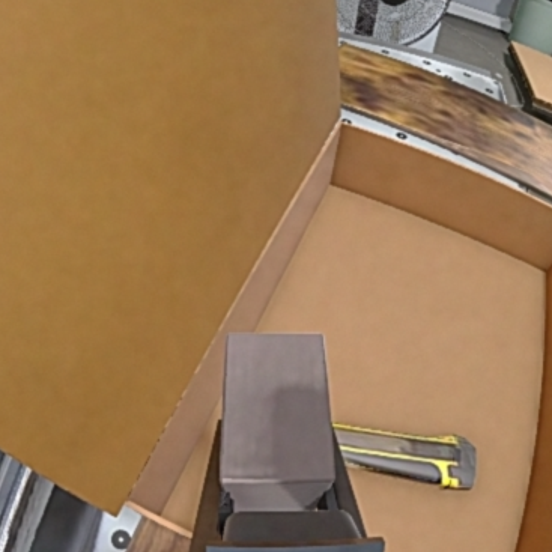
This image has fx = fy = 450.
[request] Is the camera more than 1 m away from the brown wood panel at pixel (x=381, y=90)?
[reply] no
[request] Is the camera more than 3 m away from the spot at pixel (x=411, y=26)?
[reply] no
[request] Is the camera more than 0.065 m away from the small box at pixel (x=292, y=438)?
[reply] yes
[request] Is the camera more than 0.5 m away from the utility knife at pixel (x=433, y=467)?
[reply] no
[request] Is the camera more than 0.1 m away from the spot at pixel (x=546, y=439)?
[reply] yes
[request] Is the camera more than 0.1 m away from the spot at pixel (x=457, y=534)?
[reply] yes
